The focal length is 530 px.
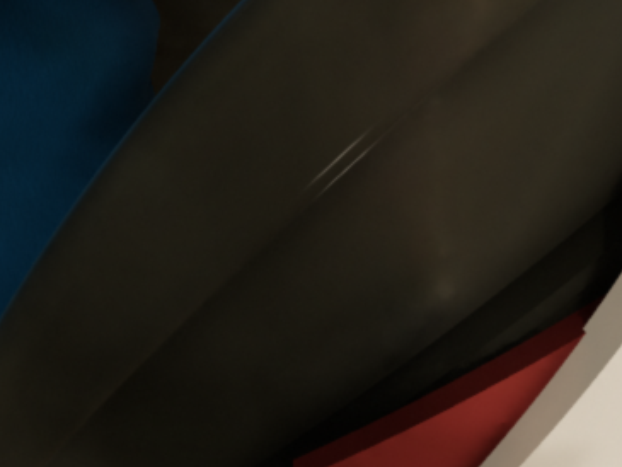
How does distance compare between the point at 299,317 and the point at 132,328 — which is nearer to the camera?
the point at 132,328

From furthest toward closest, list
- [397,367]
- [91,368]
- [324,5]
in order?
[397,367]
[91,368]
[324,5]

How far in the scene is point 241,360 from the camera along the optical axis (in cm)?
10.5

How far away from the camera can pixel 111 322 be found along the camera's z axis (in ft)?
0.258

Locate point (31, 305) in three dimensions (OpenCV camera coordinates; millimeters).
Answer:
(-47, 11, 79)

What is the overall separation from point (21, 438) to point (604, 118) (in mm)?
128

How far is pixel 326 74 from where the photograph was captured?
63mm

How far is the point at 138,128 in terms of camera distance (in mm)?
69

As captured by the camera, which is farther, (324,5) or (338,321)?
(338,321)

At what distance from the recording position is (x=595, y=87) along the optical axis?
80 mm

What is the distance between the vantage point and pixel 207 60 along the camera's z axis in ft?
0.211

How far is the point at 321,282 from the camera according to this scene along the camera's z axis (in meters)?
0.097

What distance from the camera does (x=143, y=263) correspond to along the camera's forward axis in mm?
74

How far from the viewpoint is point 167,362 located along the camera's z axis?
10.6 centimetres

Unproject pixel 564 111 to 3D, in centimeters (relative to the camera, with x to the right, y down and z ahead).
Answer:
(4.3, -2.2, 8.3)

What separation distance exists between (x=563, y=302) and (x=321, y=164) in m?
0.054

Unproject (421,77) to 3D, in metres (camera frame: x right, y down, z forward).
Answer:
(0.014, -0.020, 0.063)

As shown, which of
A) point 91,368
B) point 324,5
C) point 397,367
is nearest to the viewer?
point 324,5

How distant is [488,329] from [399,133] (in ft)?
0.134

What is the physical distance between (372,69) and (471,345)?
0.191 feet

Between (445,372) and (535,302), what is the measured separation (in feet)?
0.072

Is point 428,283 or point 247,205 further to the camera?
point 428,283

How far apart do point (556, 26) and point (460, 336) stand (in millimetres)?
60
